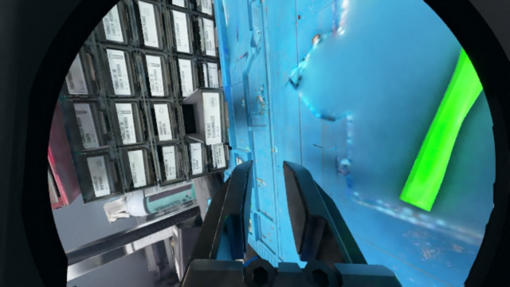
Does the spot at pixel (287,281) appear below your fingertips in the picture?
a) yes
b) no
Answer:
a
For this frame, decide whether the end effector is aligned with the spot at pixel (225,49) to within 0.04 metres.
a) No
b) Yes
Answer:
a
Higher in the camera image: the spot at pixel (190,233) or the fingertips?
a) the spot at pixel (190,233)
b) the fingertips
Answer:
b
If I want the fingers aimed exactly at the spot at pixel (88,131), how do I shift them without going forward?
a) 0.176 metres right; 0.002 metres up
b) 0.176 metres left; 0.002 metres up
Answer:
b
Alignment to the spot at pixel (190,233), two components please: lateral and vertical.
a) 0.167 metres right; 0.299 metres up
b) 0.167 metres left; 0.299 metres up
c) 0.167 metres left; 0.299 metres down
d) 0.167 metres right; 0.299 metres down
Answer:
c
